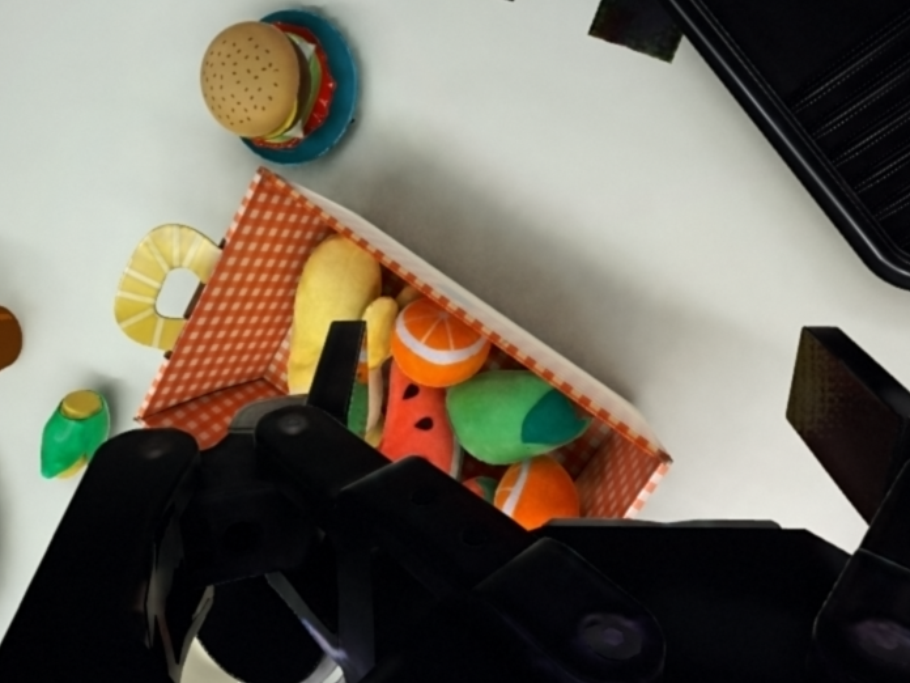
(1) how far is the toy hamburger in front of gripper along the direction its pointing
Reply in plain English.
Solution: The axial distance from the jaws to the toy hamburger is 31.8 centimeters.
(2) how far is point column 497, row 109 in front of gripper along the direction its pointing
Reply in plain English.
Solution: The axial distance from the jaws to point column 497, row 109 is 33.2 centimeters.
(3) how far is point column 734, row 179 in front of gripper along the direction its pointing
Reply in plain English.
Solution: The axial distance from the jaws to point column 734, row 179 is 27.4 centimeters.
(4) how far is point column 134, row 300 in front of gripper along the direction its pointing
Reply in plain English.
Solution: The axial distance from the jaws to point column 134, row 300 is 26.4 centimeters.
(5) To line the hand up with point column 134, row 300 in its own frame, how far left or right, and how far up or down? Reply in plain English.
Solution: Aligning the claw with point column 134, row 300 in the gripper frame takes 20.1 centimeters left and 10.3 centimeters down.
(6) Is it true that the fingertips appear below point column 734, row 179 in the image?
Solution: Yes.
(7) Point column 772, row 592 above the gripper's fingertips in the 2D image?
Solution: No.
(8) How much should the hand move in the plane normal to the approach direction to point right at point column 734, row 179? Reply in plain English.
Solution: The sideways and vertical offset from the gripper's axis to point column 734, row 179 is 13.4 centimeters right and 3.5 centimeters down.
